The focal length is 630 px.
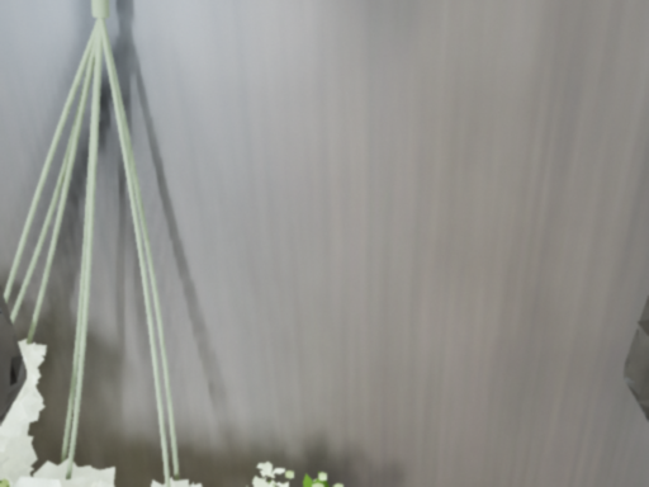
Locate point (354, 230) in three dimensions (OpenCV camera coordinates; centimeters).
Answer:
(1.0, -0.5, 22.1)

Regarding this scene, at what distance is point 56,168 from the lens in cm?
22.0

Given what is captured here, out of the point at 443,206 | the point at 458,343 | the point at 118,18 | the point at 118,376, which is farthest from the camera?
the point at 118,376

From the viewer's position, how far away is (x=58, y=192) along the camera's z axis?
8.42 inches

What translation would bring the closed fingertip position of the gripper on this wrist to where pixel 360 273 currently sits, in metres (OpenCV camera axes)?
(0.013, 0.004, 0.151)

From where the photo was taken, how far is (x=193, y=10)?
190 mm

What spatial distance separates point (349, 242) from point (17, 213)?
0.400 ft

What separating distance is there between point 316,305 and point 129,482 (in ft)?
0.453

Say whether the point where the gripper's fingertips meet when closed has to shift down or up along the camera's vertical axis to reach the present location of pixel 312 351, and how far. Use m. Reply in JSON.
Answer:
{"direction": "down", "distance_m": 0.035}

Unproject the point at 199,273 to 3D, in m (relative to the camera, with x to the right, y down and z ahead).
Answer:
(-0.047, 0.011, 0.235)

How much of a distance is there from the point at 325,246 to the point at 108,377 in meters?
0.114

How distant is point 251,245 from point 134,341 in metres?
0.069

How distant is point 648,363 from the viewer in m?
0.077

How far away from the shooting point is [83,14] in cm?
19.4

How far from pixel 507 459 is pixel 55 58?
23.2 cm

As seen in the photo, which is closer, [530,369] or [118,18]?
[118,18]

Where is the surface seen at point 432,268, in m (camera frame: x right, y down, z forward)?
(0.039, 0.009, 0.225)

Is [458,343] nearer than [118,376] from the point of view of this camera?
Yes

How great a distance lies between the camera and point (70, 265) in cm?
23.9

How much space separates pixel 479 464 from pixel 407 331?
7.6 cm

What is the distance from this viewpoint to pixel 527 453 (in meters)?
0.264

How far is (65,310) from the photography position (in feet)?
0.819

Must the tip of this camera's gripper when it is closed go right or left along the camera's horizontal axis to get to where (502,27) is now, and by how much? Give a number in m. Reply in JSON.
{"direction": "right", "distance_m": 0.052}

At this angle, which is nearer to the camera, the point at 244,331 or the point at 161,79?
the point at 161,79

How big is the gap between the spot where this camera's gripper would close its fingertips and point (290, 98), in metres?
0.134

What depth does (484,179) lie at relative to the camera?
0.207 metres

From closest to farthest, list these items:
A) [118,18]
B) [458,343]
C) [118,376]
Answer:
[118,18] → [458,343] → [118,376]
